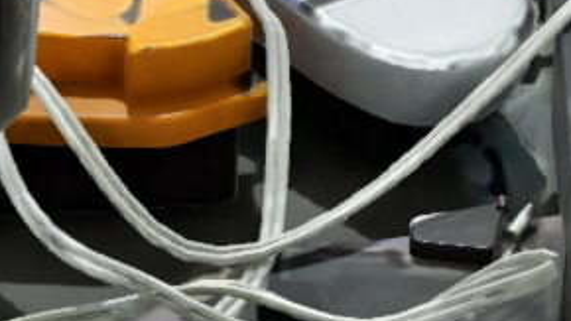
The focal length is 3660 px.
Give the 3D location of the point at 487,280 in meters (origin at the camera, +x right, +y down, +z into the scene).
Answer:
(0.048, 0.028, 0.866)

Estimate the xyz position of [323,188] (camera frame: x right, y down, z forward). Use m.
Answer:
(0.010, 0.007, 0.977)

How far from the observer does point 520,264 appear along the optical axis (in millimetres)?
864

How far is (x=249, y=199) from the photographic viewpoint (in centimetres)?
97.1

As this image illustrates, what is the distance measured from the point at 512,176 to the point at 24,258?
136 mm

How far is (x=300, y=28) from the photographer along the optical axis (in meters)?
0.975

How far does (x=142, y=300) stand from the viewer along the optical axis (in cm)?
88.9

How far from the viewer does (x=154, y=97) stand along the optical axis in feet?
3.100

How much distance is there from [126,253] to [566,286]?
11.6 centimetres

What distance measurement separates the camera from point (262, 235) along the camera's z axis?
0.925m

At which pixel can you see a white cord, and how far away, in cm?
(481, 292), 86.0 cm

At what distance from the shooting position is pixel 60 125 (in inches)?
36.00

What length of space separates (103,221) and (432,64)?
0.314 ft

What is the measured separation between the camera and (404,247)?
3.044 ft

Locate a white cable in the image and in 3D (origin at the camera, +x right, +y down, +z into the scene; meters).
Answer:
[121,192], at (-0.041, 0.008, 0.912)

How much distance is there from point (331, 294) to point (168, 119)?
0.219ft
